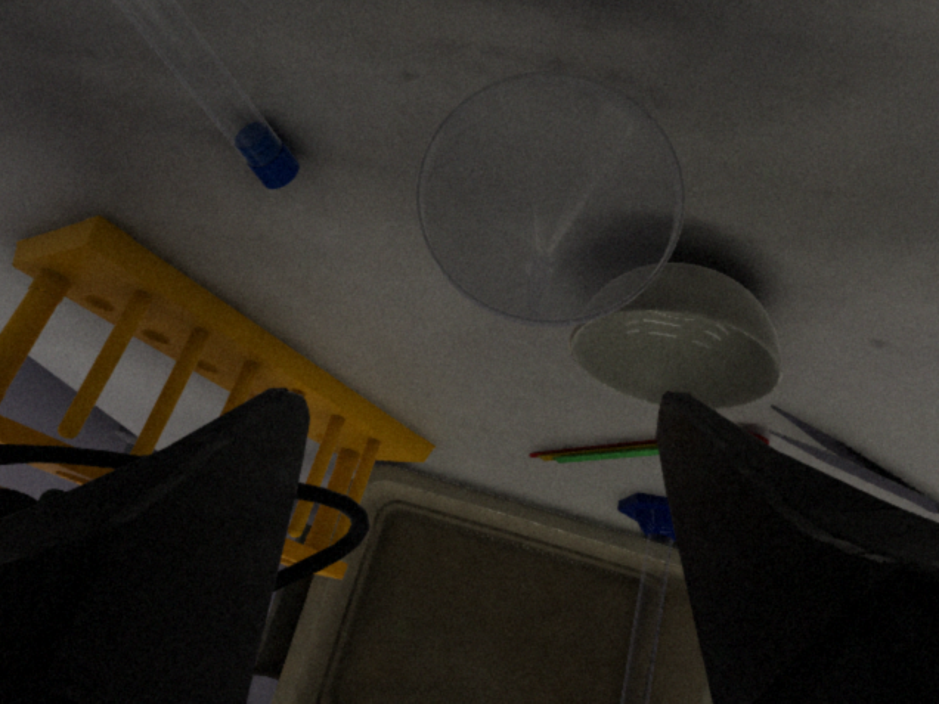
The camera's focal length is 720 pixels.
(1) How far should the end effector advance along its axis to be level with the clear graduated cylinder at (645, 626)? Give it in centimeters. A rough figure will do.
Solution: 4 centimeters
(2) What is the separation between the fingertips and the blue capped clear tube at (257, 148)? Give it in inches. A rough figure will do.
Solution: 4 inches
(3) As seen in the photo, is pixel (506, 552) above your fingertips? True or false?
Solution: false
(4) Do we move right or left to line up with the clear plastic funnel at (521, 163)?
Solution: right
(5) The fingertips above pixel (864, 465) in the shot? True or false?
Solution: true
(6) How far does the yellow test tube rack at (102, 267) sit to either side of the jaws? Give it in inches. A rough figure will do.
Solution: 7 inches to the left
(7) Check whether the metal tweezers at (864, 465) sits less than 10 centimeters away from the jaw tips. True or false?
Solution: false
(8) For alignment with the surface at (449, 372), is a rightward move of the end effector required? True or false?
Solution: false
